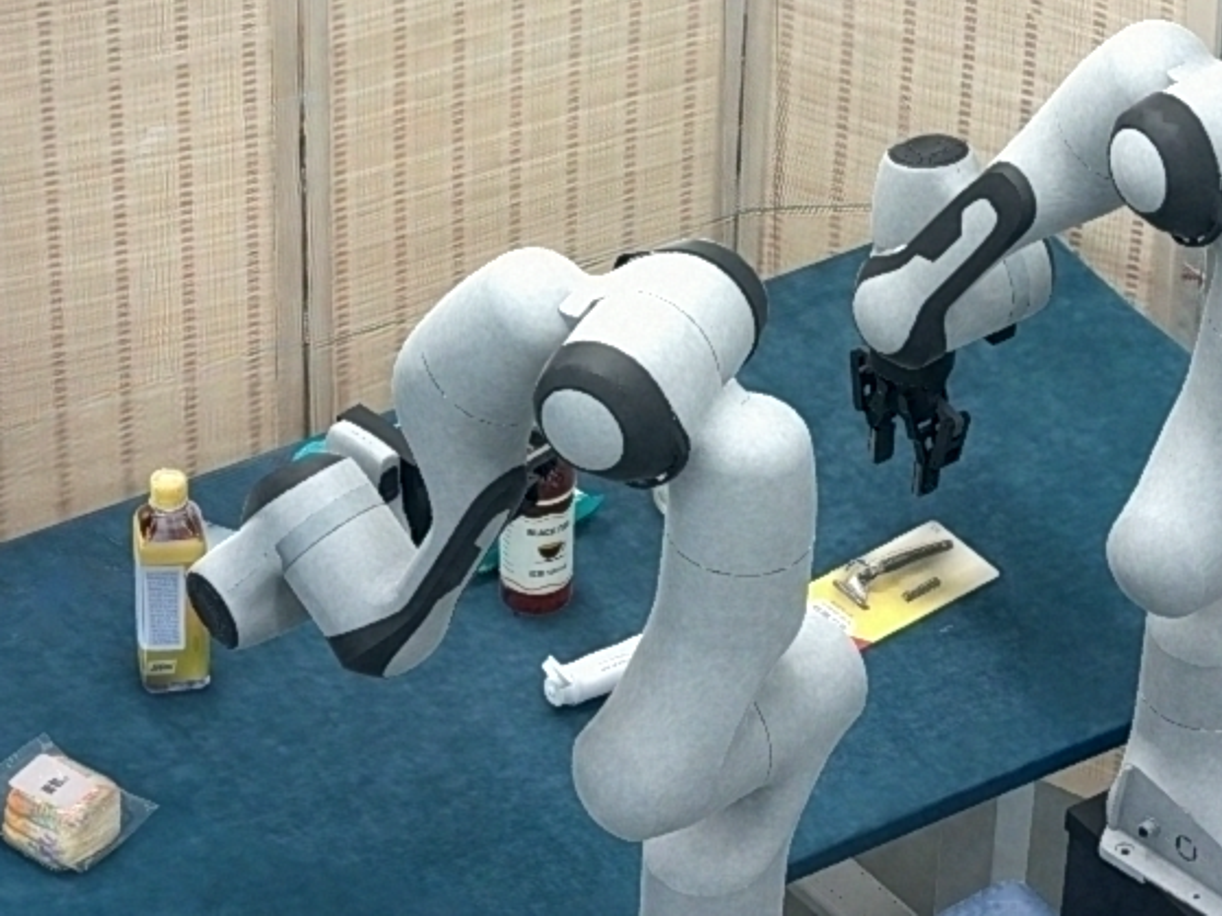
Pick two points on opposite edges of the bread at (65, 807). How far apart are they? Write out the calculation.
True size ≈ 8.7 cm
Edges: (33, 859), (90, 769)
Size in the image = √((90 - 33)² + (859 - 769)²) = 107 px
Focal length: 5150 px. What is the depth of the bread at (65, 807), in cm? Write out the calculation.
Depth = focal length · true size / size in the image = 5150 · 8.7 / 107 = 418.7 cm
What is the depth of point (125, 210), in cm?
486.1
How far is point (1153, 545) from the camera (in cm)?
403.4
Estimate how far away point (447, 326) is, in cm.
374.2
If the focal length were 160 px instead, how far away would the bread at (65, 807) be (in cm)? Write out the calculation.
Depth = focal length · true size / size in the image = 160 · 8.7 / 107 = 13.0 cm
